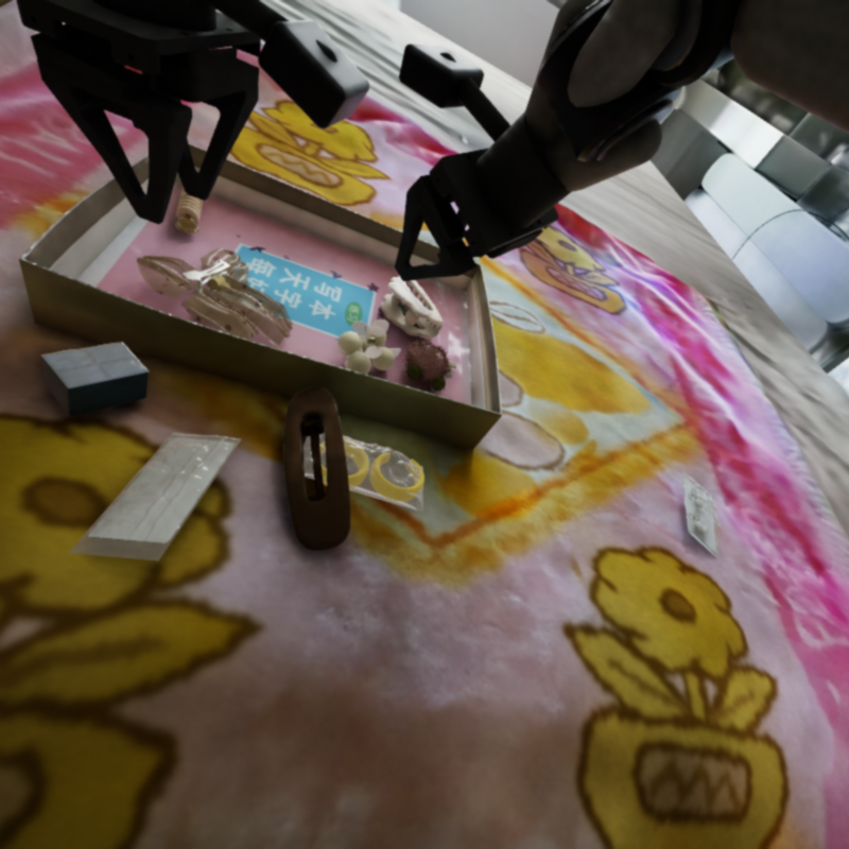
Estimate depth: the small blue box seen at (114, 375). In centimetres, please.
26.7
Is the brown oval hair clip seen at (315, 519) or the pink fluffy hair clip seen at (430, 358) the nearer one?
brown oval hair clip
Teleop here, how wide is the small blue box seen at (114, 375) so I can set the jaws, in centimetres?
3.5
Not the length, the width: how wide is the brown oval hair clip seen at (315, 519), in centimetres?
3.5
